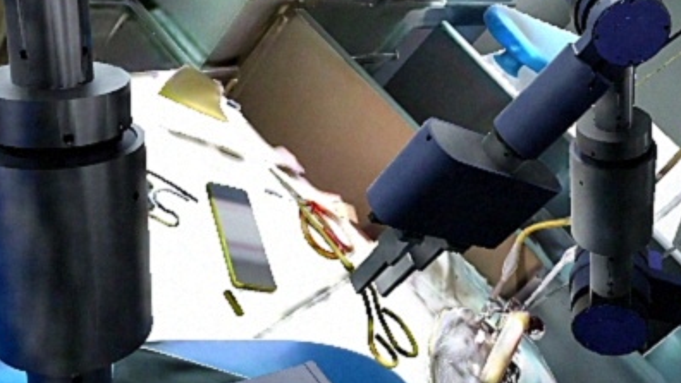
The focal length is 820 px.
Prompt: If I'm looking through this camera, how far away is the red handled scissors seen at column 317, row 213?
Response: 1.2 m from the camera.

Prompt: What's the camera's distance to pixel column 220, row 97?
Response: Around 1.3 m.

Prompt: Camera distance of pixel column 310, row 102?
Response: That's 1.5 m.

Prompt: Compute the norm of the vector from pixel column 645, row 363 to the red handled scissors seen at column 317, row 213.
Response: Close to 0.6 m.

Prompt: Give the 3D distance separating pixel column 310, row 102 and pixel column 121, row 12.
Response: It's about 0.4 m.

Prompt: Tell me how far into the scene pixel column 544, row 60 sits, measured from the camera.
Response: Roughly 2.2 m.

